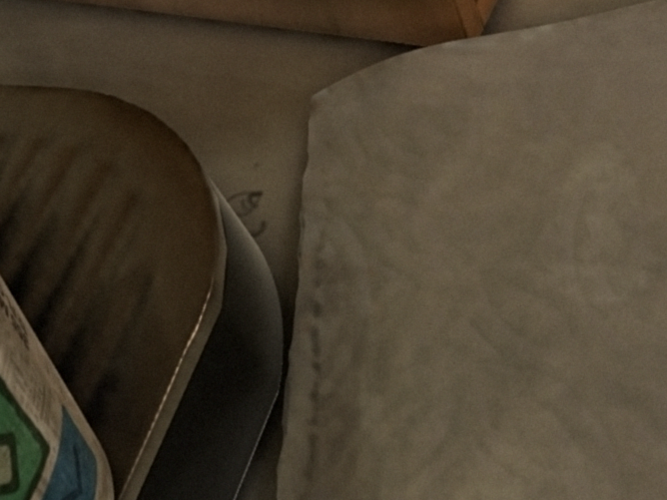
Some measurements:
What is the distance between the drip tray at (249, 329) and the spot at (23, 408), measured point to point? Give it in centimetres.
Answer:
8.2 centimetres
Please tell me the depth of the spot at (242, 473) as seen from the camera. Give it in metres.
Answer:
0.294 metres
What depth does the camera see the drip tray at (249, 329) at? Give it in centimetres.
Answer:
29.4 centimetres
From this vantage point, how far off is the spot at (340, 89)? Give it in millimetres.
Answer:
352 millimetres
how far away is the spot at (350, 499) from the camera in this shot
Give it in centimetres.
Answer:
27.8 centimetres
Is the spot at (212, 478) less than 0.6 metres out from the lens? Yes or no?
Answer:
Yes
